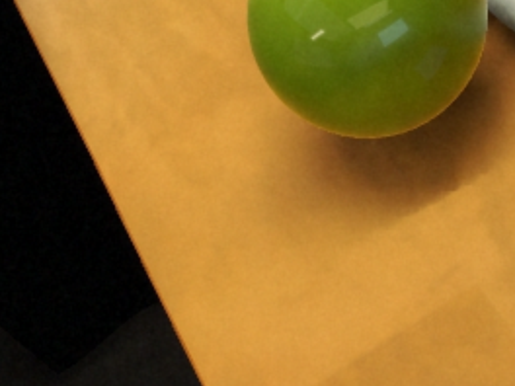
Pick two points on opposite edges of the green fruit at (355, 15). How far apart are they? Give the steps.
Physical span ≈ 6.2 cm
Edge pixels: (247, 15), (487, 15)
Span in pixels = 487 - 247 = 240 px
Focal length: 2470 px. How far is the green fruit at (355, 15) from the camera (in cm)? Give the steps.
Depth = focal length × physical span / span in pixels = 2470 × 6.2 / 240 = 63.8 cm
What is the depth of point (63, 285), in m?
2.042
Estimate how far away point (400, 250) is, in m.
0.634
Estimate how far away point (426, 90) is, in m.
0.634
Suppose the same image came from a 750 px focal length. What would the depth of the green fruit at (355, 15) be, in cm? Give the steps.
Depth = focal length × physical span / span in pixels = 750 × 6.2 / 240 = 19.4 cm
